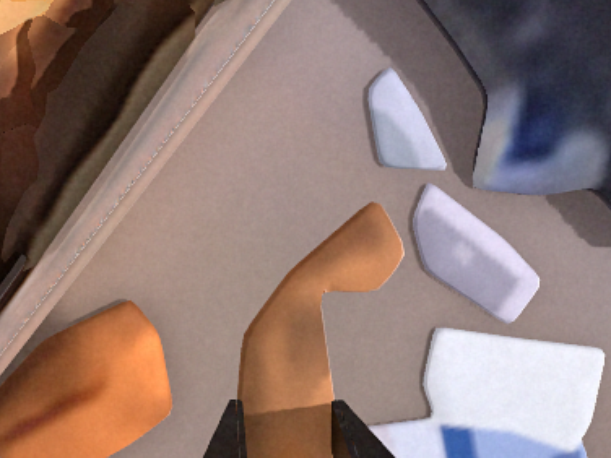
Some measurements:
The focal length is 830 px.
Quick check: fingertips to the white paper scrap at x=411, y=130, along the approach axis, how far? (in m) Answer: 0.07 m
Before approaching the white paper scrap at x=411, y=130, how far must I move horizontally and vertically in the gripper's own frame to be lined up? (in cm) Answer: right by 4 cm; up by 4 cm
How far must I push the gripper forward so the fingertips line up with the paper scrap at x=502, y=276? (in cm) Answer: 7 cm
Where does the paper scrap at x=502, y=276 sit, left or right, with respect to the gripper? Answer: right
